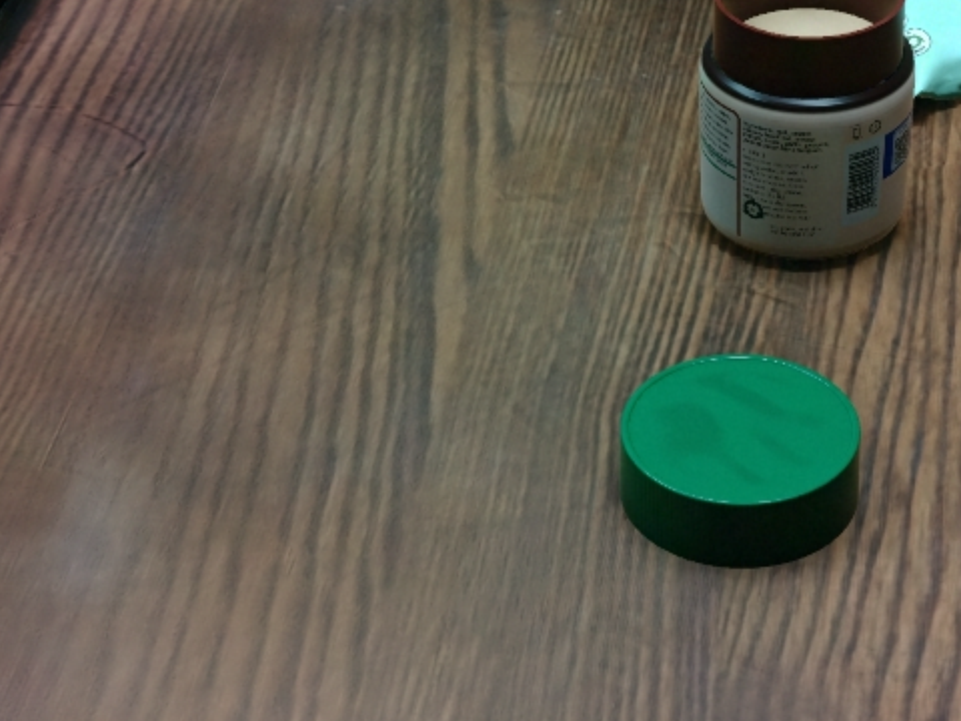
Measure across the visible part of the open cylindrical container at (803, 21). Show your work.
Physical size ≈ 6.6 cm
Edge pixels: (698, 103), (912, 103)
Size in the image = 912 − 698 = 214 px
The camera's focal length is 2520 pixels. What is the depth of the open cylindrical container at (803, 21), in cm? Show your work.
Depth = focal length × physical size ÷ size in the image = 2520 × 6.6 ÷ 214 = 77.7 cm
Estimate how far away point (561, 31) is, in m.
0.932
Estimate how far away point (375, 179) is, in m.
0.858
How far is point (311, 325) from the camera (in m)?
0.792
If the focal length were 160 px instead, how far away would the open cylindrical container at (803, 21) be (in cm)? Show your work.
Depth = focal length × physical size ÷ size in the image = 160 × 6.6 ÷ 214 = 4.9 cm
